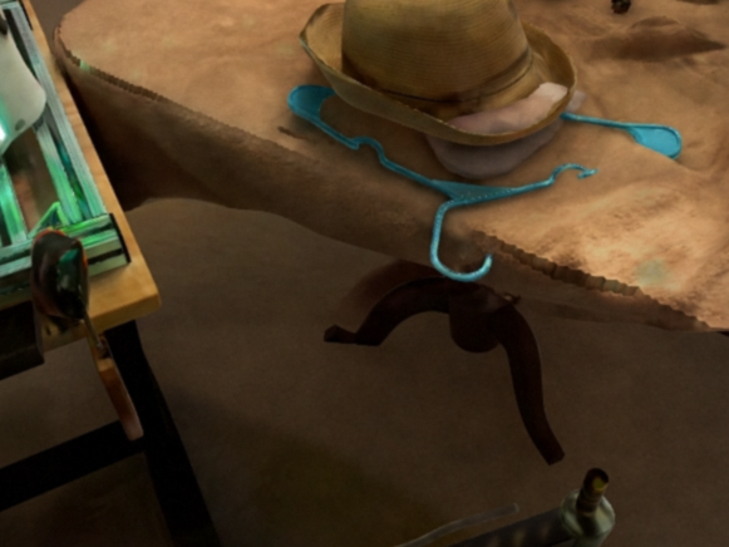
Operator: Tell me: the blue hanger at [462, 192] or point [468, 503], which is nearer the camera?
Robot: blue hanger at [462, 192]
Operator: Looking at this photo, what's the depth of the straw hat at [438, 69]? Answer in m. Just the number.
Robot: 0.79
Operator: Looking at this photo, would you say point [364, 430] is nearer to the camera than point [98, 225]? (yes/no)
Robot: No.
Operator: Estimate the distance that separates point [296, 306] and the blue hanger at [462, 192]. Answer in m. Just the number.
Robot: 0.97
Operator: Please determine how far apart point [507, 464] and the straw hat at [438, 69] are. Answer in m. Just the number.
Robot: 0.88
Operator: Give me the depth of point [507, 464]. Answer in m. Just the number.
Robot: 1.45
